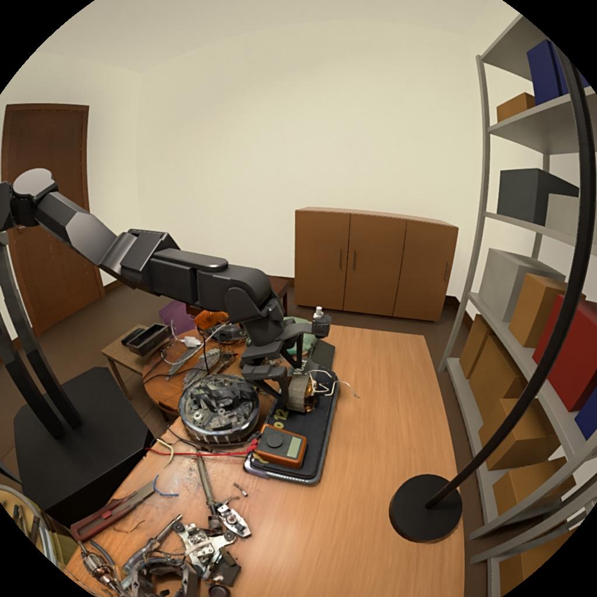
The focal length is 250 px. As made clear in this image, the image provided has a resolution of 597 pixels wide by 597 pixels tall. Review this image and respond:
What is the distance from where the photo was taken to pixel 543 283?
548 mm

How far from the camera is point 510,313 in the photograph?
0.77 metres

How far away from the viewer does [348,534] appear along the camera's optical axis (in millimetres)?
236

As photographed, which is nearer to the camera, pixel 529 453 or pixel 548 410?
pixel 548 410

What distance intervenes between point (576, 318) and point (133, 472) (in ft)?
3.55

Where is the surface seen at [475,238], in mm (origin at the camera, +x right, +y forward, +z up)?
(862, 977, 291)

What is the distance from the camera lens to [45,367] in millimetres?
482

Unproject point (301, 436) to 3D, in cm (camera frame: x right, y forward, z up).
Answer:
(0.4, 35.3, -21.8)

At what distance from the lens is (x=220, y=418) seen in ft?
1.20

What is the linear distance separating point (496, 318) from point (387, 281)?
3.209ft

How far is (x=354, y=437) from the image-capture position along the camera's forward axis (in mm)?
405

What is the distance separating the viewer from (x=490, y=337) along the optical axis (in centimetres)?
91.2

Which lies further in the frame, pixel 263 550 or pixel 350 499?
pixel 350 499

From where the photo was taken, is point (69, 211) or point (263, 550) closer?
point (263, 550)

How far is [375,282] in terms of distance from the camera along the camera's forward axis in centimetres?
178.7

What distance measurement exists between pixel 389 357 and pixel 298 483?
41.7 centimetres

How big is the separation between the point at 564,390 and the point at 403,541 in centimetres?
61.7
